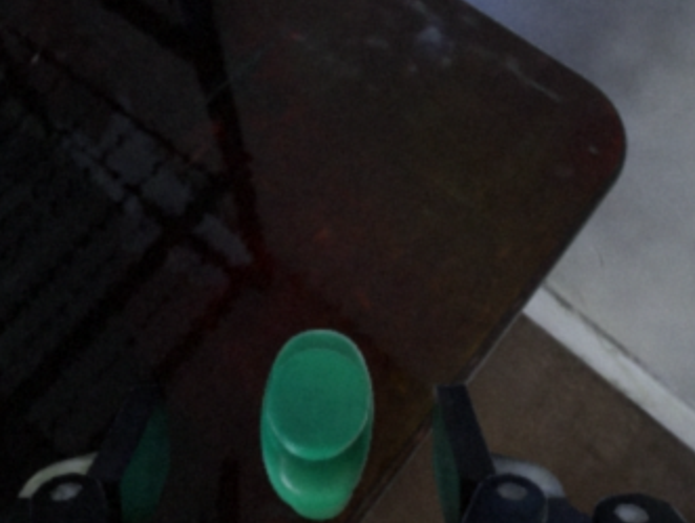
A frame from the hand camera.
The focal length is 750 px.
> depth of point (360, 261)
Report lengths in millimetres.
About 275 millimetres
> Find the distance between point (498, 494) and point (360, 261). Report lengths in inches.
About 5.9 inches
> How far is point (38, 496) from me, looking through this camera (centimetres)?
About 13.0 centimetres
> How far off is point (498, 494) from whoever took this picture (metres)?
About 0.132 metres
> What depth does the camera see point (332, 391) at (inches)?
About 6.3 inches
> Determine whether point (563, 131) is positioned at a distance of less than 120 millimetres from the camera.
No
